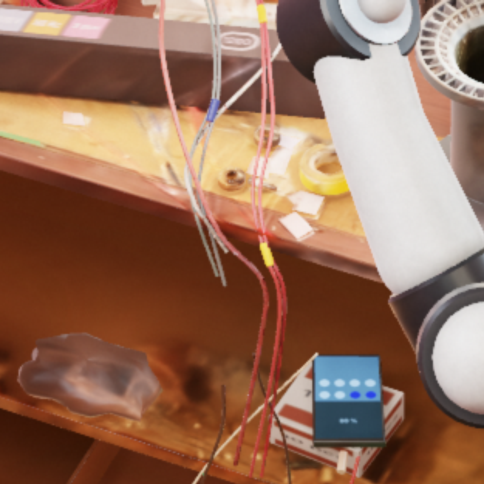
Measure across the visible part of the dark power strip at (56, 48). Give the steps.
Actual span ≈ 7.9 cm
Endpoints: (52, 92), (60, 9)
Span in the image = √((60 − 52)² + (92 − 9)²) = 83 px
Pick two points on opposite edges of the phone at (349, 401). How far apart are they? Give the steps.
Actual span ≈ 7.0 cm
Endpoints: (312, 401), (383, 401)
Span in the image = 383 − 312 = 71 px
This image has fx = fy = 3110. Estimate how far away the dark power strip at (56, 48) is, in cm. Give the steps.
Distance = focal length × actual span ÷ span in the image = 3110 × 7.9 ÷ 83 = 296.0 cm
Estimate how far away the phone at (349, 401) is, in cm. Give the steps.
Distance = focal length × actual span ÷ span in the image = 3110 × 7.0 ÷ 71 = 306.6 cm
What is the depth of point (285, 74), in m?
2.924
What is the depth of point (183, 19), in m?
2.974
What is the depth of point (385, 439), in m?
3.116
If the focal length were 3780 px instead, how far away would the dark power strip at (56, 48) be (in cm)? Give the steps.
Distance = focal length × actual span ÷ span in the image = 3780 × 7.9 ÷ 83 = 359.8 cm
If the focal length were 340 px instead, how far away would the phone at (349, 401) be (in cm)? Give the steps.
Distance = focal length × actual span ÷ span in the image = 340 × 7.0 ÷ 71 = 33.5 cm
